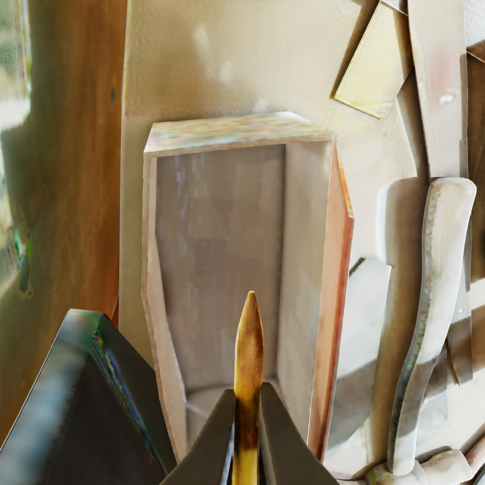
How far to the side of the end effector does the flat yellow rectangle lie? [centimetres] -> right: 6.2
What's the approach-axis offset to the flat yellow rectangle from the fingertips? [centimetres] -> 11.5
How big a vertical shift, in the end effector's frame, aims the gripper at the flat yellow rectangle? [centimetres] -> up: 9.7
